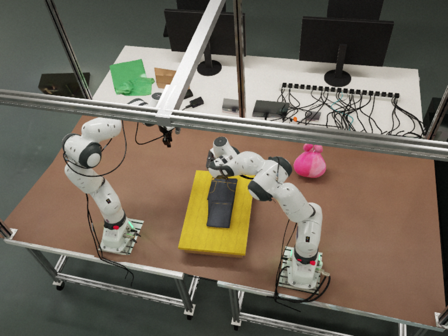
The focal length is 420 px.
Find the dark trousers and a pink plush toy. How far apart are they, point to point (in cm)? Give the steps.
Dark trousers: pixel (221, 202), depth ~ 239.6 cm
Pink plush toy: pixel (315, 165), depth ~ 251.0 cm
Offset in the image plane ~ 59.6 cm
Depth offset = 251.0 - 239.6 = 11.4 cm
Distance = sqrt(offset in the image plane**2 + depth offset**2) = sqrt(59.6**2 + 11.4**2) = 60.7 cm
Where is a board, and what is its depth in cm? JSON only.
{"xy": [193, 237], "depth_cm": 228.5}
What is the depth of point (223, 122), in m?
1.298
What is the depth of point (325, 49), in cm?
303.6
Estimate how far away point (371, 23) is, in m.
2.809
